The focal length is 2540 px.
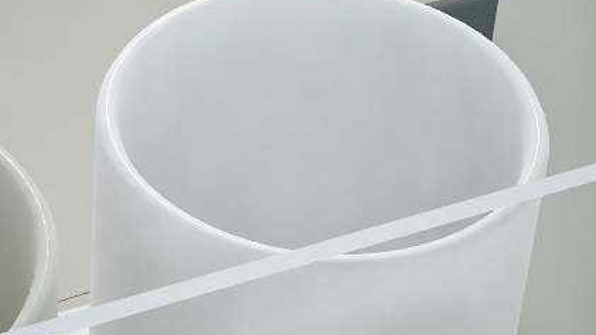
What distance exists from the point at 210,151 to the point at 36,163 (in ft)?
6.44

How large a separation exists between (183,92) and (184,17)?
0.060 ft

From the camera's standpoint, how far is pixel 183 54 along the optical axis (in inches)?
19.50

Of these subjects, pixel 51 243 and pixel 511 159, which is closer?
pixel 51 243

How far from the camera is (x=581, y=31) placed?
1.671 ft

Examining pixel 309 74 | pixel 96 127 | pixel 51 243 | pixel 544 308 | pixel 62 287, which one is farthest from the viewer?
pixel 62 287

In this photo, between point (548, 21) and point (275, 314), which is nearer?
point (275, 314)

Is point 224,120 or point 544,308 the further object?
point 544,308

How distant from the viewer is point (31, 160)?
2468 millimetres

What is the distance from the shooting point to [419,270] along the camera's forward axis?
1.453 feet

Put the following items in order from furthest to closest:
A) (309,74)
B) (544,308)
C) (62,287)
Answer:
(62,287) > (544,308) > (309,74)

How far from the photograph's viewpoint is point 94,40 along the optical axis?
262.3 cm

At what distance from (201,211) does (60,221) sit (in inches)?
74.29

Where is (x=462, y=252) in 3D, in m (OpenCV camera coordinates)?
(0.029, 0.015, 0.446)

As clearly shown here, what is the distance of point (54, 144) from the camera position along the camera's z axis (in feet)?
8.16

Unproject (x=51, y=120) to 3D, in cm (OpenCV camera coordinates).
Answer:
(-24.5, -4.6, 251.7)

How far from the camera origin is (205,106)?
1.670 ft

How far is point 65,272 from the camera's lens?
2.35m

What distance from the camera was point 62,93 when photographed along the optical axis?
2551 millimetres

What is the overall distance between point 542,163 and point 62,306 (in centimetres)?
187.2

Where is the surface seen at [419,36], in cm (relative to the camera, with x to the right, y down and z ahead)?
(2.4, -2.6, 49.9)

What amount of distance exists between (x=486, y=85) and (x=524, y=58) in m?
0.04

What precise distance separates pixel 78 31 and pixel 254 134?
212.8cm
